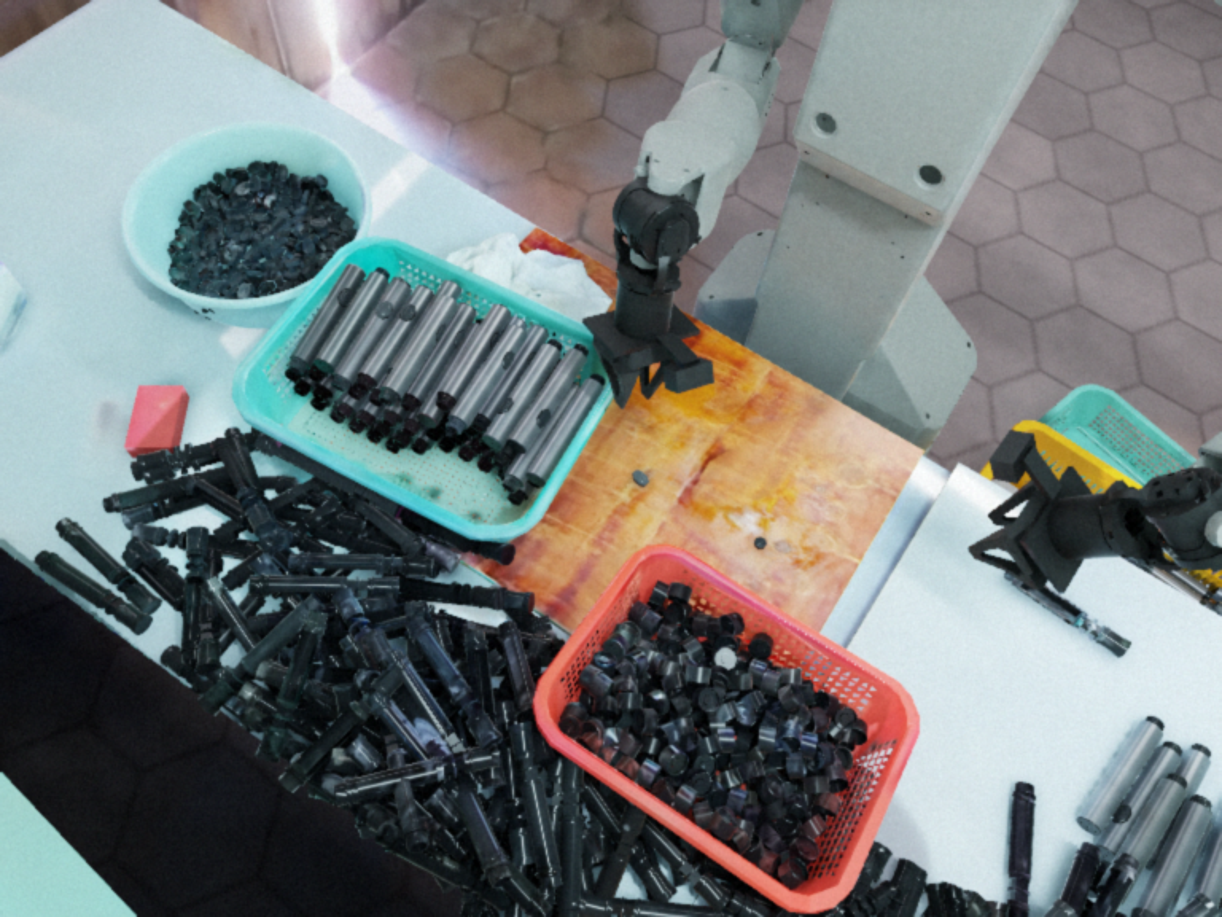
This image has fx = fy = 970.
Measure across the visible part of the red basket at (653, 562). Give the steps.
Real size ≈ 34.2 cm
Opposite edges: (584, 616), (881, 823)
Apparent size = √((881 − 584)² + (823 − 616)²) = 362 px
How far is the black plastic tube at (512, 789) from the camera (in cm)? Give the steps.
Real size ≈ 15.0 cm
Opposite edges: (495, 703), (528, 864)
Apparent size = √((528 − 495)² + (864 − 703)²) = 164 px
Depth = focal length × real size / apparent size = 970 × 15.0 / 164 = 88.7 cm
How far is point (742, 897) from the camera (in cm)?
92.7
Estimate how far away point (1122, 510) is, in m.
0.831
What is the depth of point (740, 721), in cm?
98.3
